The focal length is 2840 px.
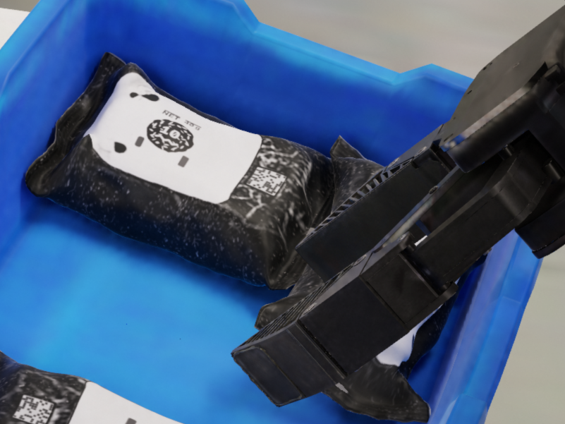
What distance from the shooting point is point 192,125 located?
1.23 meters

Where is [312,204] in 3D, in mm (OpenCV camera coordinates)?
(13, -3, 1227)

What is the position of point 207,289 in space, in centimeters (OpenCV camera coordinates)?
(-3.2, 3.3, 120.7)

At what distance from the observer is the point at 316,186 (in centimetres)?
123.3

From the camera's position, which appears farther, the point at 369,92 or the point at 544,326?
the point at 544,326

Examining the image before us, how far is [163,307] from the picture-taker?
1192 millimetres

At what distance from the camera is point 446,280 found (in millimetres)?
943

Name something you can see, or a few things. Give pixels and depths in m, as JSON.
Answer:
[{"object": "black packet", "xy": [165, 154], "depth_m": 1.210}]

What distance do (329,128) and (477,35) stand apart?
5.195ft

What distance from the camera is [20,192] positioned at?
1.20 meters

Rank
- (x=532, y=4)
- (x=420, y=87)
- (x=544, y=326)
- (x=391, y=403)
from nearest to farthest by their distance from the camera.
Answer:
(x=391, y=403)
(x=420, y=87)
(x=544, y=326)
(x=532, y=4)

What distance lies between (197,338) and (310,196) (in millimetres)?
90

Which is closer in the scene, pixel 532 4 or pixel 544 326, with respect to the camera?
pixel 544 326

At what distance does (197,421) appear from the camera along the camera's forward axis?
1.14 meters

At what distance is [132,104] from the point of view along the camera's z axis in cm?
122.7

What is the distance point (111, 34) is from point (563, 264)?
1.34 m

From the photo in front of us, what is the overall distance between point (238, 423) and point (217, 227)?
95mm

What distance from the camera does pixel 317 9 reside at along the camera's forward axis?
2.79 metres
